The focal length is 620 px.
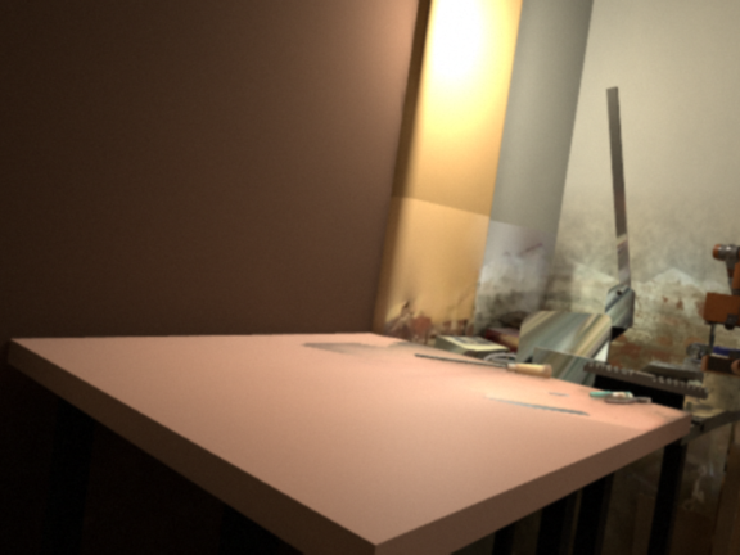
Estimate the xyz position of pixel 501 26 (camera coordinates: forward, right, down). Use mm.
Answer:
(2454, 513, -984)

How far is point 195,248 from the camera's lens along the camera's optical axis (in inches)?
64.45

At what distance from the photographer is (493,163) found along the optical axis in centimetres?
253.0

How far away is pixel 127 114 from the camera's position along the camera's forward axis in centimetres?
143.6

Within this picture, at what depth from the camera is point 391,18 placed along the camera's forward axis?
2.14 metres

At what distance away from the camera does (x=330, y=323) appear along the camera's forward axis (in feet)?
6.91

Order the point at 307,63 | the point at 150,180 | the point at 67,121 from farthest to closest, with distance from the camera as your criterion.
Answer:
1. the point at 307,63
2. the point at 150,180
3. the point at 67,121

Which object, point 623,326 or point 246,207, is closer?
point 246,207

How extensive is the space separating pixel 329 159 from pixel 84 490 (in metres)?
1.20

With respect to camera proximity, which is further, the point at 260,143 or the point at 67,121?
the point at 260,143

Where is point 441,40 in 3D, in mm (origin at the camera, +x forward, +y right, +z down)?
(2230, 253, -849)

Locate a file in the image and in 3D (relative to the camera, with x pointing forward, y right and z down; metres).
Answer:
(546, 370), at (1.817, 0.507, 0.269)

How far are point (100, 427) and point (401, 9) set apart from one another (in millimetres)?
1670

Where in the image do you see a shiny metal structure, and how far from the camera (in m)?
[578, 333], 1.998 m

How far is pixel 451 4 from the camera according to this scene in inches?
88.33

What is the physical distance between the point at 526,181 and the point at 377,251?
37.36 inches

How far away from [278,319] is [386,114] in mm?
831

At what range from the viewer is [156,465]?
162.9 cm

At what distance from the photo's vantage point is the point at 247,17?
1.67 metres
